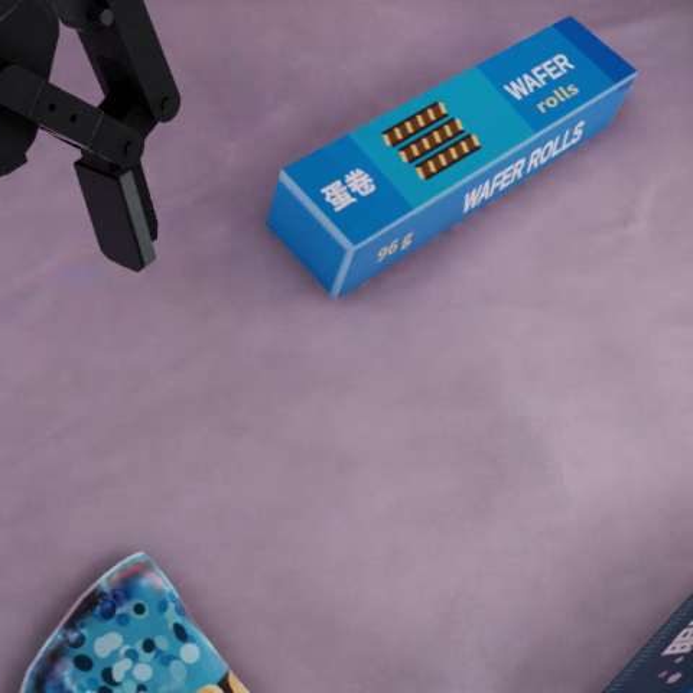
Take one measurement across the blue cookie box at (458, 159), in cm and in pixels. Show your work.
Physical size ≈ 6.7 cm
Edges: (418, 96), (487, 203)
Size in the image = √((487 − 418)² + (203 − 96)²) = 127 px
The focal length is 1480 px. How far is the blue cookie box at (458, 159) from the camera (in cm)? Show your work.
Distance = focal length × physical size ÷ size in the image = 1480 × 6.7 ÷ 127 = 78.1 cm
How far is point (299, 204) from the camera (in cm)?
70.2
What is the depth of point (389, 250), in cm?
71.7
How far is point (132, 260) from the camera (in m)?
0.489
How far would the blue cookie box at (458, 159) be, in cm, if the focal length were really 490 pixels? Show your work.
Distance = focal length × physical size ÷ size in the image = 490 × 6.7 ÷ 127 = 25.9 cm
